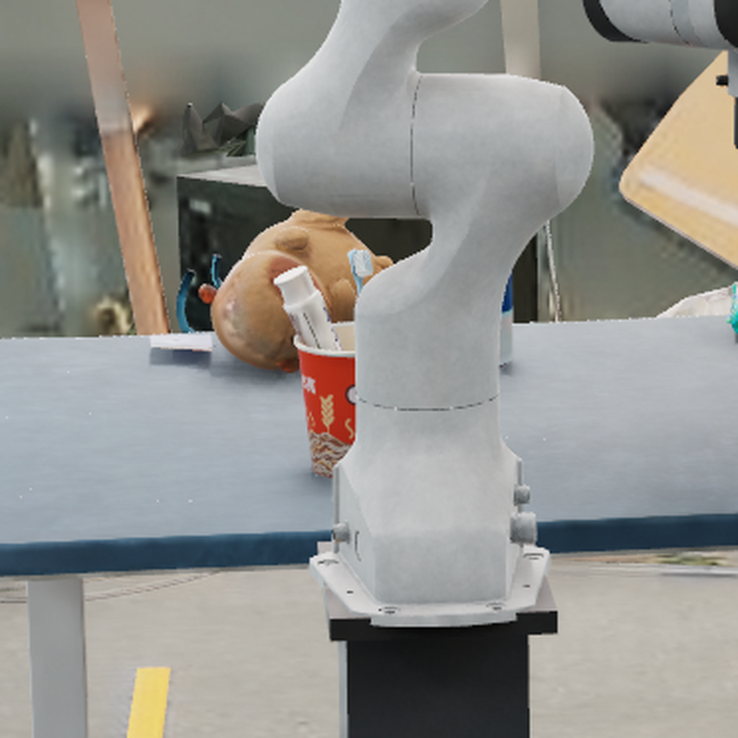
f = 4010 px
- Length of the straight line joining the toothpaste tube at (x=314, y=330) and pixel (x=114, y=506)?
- 0.23 meters
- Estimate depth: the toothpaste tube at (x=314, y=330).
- It's roughly 3.41 meters from the lens.
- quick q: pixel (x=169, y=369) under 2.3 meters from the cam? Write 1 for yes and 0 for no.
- 0
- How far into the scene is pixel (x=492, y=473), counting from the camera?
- Around 3.04 meters.
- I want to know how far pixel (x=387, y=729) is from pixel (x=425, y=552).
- ~0.17 meters
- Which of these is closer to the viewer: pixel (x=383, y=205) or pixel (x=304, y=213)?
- Pixel (x=383, y=205).
